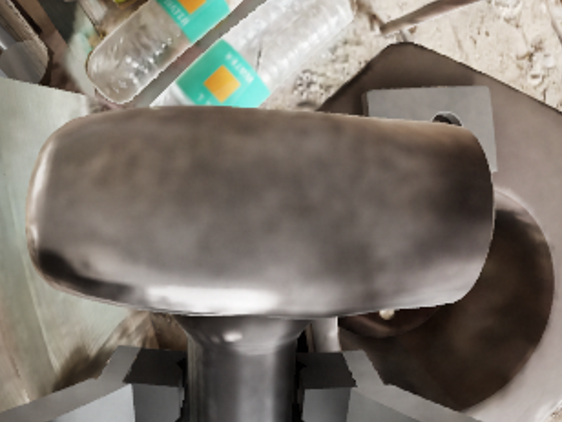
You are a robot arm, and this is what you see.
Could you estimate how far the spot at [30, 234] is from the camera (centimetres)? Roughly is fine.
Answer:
Roughly 6cm.
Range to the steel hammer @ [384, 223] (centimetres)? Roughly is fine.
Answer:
Maybe 6cm.
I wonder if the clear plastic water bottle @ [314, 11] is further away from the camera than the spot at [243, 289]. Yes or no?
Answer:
Yes
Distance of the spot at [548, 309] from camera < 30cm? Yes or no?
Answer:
Yes
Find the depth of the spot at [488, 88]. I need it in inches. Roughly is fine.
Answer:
Depth: 4in.
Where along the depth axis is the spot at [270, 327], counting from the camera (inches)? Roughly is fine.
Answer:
Maybe 3in.
